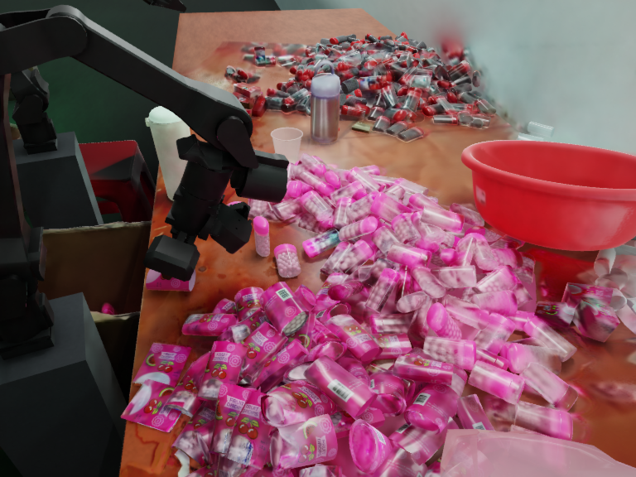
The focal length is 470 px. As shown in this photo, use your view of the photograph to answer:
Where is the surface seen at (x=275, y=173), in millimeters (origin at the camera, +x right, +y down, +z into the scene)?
(-57, -87, 625)

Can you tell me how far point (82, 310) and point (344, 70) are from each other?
0.922 meters

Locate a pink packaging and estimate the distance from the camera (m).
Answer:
(214, 327), 0.621 m

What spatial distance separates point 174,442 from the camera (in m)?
0.523

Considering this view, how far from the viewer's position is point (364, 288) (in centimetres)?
70.0

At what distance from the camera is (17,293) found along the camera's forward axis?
560 millimetres

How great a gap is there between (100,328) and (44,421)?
0.574 ft

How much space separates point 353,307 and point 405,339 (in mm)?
94

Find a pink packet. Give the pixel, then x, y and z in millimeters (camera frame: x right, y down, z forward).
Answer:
(159, 362), at (-208, 162, 615)

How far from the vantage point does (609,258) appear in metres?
0.753

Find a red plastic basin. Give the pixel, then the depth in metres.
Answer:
[538, 196], 0.696 metres

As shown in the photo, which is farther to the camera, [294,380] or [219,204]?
[219,204]

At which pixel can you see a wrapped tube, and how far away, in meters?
(280, 309), 0.579 meters

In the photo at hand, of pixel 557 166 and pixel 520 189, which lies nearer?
pixel 520 189

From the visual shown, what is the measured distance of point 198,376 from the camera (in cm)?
56.2

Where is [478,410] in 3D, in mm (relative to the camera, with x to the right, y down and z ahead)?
(186, 200, 545)

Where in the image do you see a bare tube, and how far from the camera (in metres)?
(350,259), 0.741 metres

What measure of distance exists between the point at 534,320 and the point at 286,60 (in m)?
1.281

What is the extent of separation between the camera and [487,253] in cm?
70.3

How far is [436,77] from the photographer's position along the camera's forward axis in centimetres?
138.8

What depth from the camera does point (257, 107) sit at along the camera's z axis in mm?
1267

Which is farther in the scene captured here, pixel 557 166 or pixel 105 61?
pixel 557 166
